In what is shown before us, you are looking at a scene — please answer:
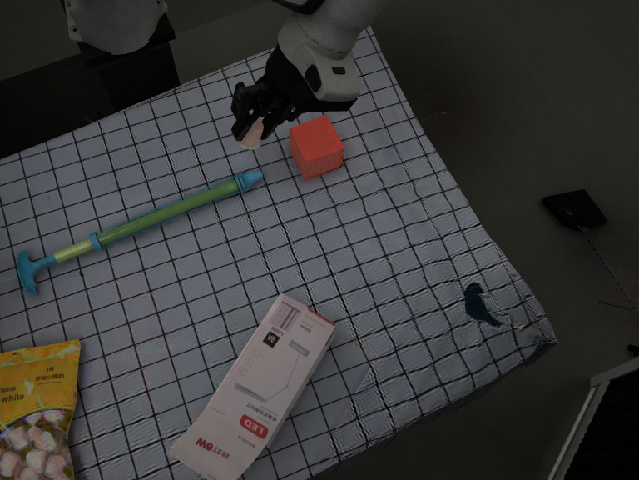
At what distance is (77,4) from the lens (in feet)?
3.905

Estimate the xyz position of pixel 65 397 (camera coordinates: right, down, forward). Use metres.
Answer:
(-0.371, 0.230, 1.017)

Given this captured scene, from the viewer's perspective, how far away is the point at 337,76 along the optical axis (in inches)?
34.12

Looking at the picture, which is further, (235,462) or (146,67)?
(146,67)

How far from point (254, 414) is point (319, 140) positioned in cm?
45.7

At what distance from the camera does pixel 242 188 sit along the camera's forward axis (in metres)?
1.168

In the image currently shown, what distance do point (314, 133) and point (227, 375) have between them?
1.391 ft

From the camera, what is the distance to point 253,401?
0.977 metres

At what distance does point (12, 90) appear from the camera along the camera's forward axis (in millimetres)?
1894

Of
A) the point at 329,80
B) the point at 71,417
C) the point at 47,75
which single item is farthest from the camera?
the point at 47,75

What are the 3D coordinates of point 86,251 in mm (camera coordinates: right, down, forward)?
(-377, 18, 1124)

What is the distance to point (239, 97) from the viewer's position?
92.6 cm

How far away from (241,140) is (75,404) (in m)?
0.462

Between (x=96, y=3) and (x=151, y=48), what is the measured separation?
14.9 cm

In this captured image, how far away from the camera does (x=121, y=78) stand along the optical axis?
1.322m

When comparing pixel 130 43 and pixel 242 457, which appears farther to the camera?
pixel 130 43

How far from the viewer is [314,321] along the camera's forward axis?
102.4 cm
